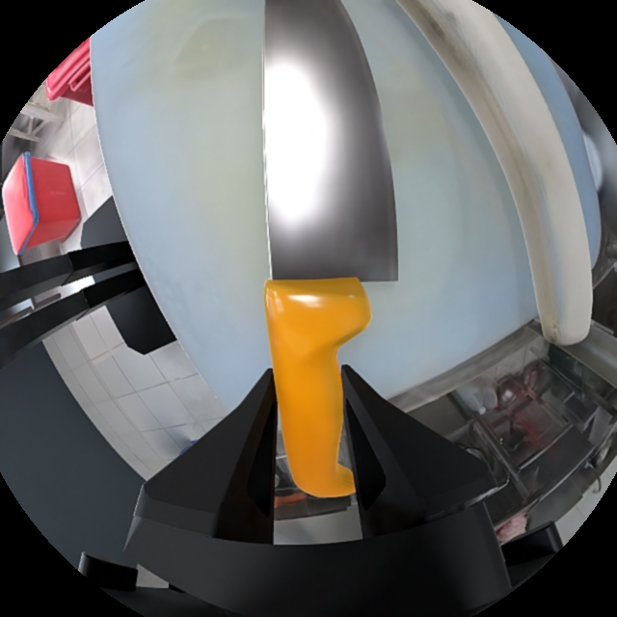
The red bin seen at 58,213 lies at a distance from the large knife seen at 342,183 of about one thousand three hundred ninety millimetres.
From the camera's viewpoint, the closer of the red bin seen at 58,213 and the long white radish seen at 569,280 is the long white radish.
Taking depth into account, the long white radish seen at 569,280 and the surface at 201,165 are one hundred seventy-seven millimetres apart.
